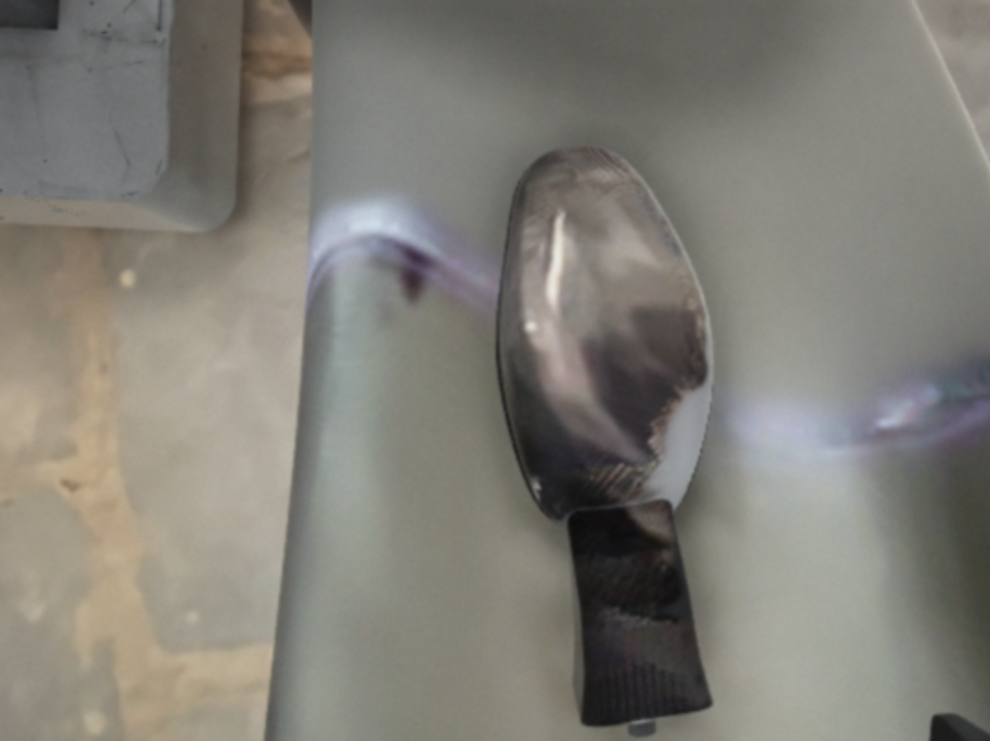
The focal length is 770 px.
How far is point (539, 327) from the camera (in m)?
0.188
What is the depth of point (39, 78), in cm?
86.2
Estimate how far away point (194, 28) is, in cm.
92.0
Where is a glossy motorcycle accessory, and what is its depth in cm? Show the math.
Pixel: (591, 350)
Endpoints: (604, 149), (604, 727)
Apparent span = 727 - 149 = 578 px
Physical span ≈ 14.5 cm
Depth = focal length * physical span / apparent span = 770 * 14.5 / 578 = 19.3 cm
